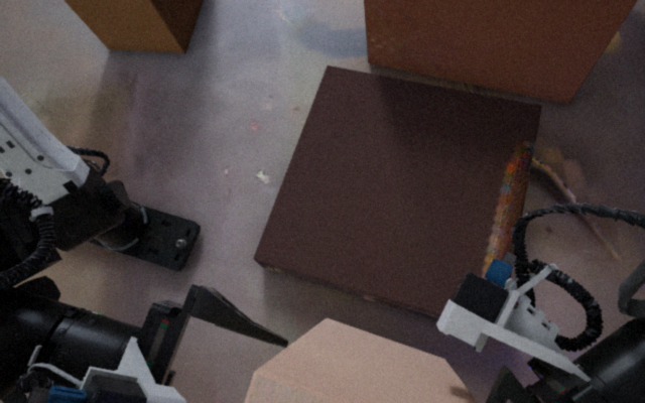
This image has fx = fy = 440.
viewer distance to the dark brown slab at [431, 187]: 21.1 inches.
camera distance difference point [212, 134] vs point [441, 203]: 5.2 inches.
range to point [43, 248]: 11.4 inches.
